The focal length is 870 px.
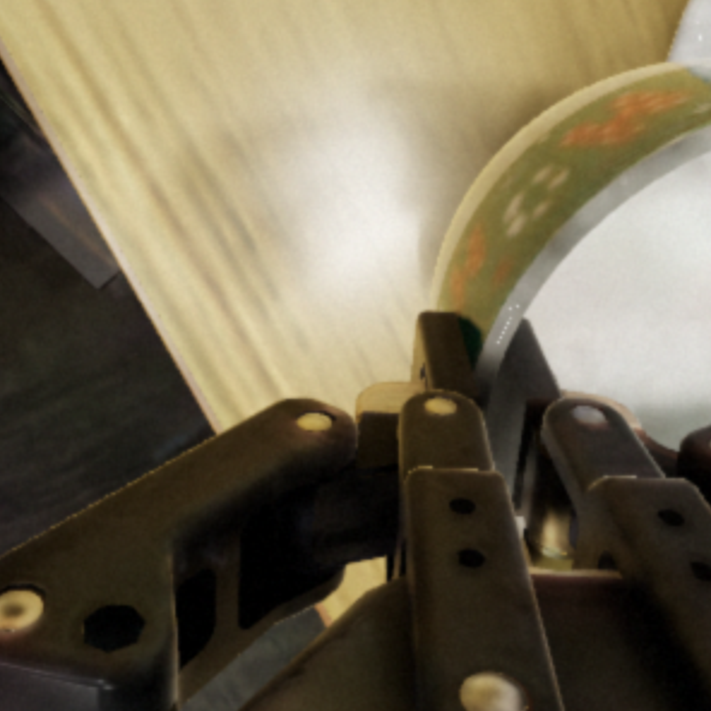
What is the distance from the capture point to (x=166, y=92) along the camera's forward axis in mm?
217

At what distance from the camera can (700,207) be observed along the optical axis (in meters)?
0.223

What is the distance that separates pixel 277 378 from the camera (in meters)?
0.253

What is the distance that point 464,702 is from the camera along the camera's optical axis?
74mm

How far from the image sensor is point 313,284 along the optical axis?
0.240m

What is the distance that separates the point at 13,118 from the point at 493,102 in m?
0.740

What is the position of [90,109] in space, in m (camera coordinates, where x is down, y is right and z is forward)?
(-0.063, -0.068, 0.218)

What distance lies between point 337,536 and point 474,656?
48 mm

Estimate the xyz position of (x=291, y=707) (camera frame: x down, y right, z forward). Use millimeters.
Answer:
(32, -6, 81)

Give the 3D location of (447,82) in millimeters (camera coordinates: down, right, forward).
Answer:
(-69, 23, 216)

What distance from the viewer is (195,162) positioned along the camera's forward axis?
22.5 cm

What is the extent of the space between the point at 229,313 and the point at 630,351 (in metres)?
0.111

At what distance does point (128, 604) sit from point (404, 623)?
0.028m

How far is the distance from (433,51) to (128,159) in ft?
0.273

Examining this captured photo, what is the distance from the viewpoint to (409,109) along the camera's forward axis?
0.219 metres

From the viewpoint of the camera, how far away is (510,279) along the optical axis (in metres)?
0.145

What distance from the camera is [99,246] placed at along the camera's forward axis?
2.944 feet
